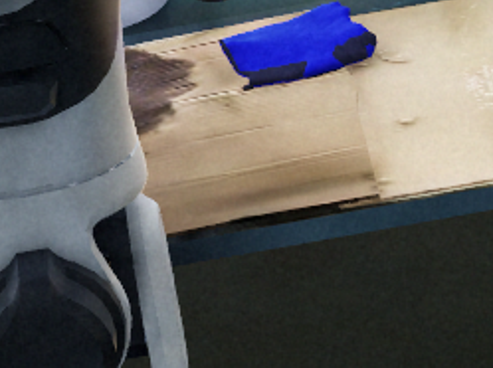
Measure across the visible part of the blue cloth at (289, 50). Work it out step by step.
Physical size ≈ 15.5 cm
Edge pixels: (233, 70), (364, 26)
Size in pixels = sqrt((364 - 233)^2 + (70 - 26)^2) = 138 px
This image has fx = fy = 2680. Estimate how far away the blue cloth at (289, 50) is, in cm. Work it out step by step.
Distance = focal length * physical size / size in pixels = 2680 * 15.5 / 138 = 301.0 cm
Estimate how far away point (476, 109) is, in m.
2.895
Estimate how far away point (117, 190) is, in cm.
250.7
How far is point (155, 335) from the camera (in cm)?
255.5
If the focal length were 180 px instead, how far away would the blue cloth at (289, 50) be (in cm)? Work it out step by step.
Distance = focal length * physical size / size in pixels = 180 * 15.5 / 138 = 20.2 cm
